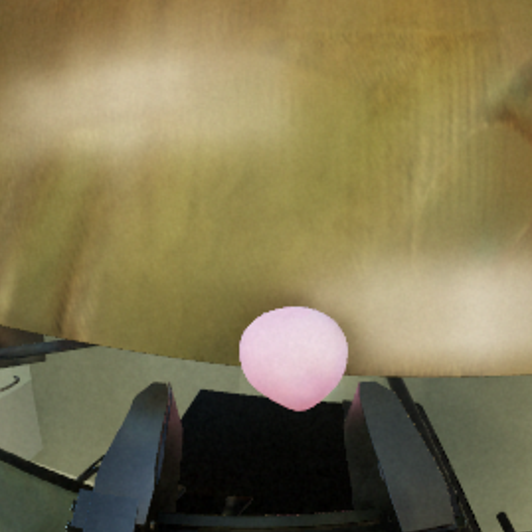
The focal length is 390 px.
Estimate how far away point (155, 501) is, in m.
0.077
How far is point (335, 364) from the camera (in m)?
0.135
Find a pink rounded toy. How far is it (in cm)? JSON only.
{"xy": [309, 341], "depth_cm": 13.4}
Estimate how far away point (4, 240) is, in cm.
19.2
